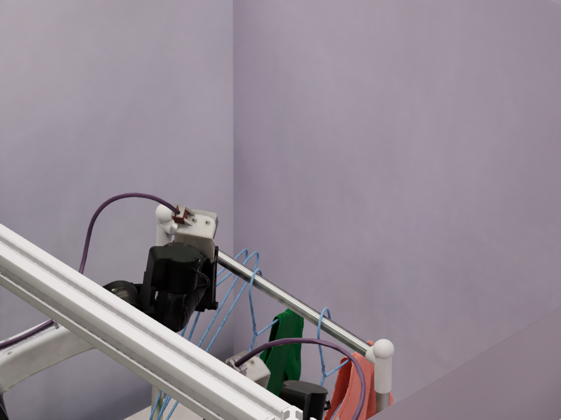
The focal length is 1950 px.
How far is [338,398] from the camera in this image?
297.9 centimetres

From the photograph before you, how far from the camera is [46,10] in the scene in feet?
9.92

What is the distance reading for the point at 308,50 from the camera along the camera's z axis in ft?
10.46

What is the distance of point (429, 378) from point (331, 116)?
1.531 ft

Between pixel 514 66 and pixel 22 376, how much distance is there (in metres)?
0.84

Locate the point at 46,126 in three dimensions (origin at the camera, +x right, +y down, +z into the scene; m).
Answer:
(-0.373, -0.134, 3.114)

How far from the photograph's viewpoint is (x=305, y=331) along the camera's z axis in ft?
11.34

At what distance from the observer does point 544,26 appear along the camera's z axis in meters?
2.79

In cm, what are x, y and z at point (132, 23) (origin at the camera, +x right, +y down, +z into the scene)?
(-23.9, -30.2, 315.6)

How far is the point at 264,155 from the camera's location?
3371 millimetres

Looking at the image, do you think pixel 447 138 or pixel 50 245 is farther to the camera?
pixel 50 245

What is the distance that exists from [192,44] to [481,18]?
1.940ft

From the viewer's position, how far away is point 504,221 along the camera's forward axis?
2.98 metres

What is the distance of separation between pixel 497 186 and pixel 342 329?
376mm

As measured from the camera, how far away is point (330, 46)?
10.318 ft

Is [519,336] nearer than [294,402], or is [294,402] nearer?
[519,336]

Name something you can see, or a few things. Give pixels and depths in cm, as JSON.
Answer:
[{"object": "blue hanger", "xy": [255, 334], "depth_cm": 292.8}]

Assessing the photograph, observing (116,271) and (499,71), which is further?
(116,271)
